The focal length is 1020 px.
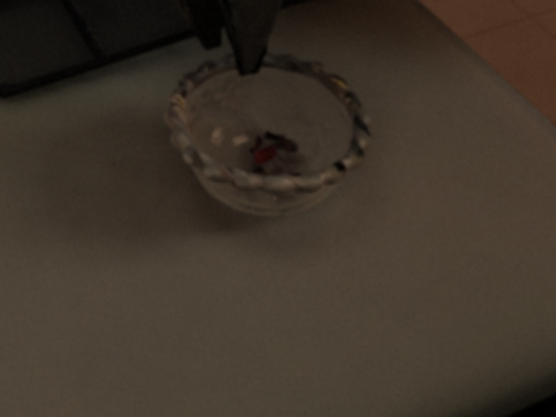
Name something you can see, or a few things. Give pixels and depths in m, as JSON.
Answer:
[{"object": "clear bowl", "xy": [299, 106], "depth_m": 0.477}]

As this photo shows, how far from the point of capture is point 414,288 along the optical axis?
0.429m

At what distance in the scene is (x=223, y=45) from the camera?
53.2 cm

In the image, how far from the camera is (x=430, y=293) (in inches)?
16.83

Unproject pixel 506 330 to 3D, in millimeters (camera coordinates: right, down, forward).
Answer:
(95, 51, 416)

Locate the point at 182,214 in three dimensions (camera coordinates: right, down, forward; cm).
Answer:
(-4.1, 0.2, 44.8)

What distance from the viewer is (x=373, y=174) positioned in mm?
474

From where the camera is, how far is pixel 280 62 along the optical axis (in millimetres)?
468

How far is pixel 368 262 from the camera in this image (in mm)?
436

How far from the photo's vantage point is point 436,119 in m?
0.504

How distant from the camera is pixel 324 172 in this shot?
0.420 metres
